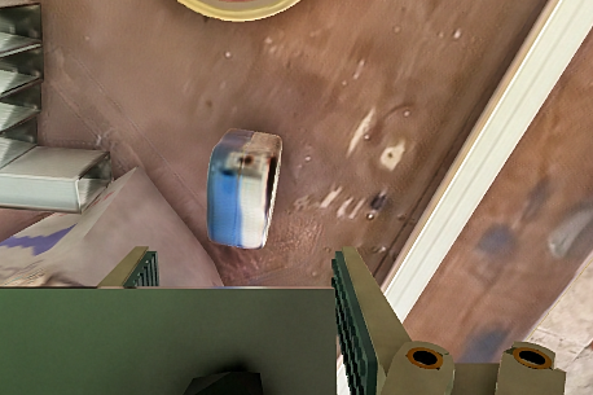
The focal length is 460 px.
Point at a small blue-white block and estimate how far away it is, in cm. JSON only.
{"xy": [240, 157], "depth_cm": 19.3}
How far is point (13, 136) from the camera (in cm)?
25.8
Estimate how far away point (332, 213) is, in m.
0.265
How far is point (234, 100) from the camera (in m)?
0.241
